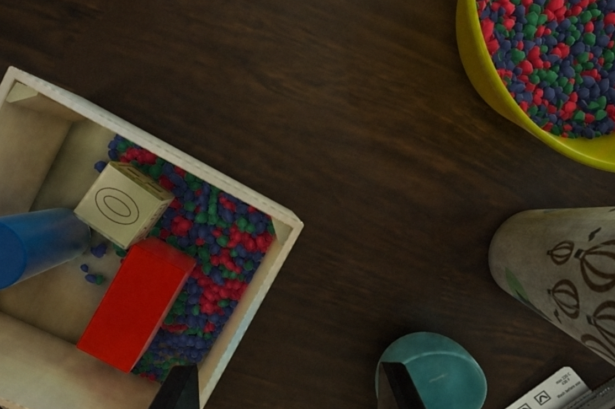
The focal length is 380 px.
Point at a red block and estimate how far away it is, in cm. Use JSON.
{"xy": [127, 340], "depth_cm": 18.7}
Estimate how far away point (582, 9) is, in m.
0.206
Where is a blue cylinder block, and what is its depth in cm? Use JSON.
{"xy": [16, 249], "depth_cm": 15.4}
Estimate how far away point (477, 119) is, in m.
0.231
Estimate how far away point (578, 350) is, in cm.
25.7
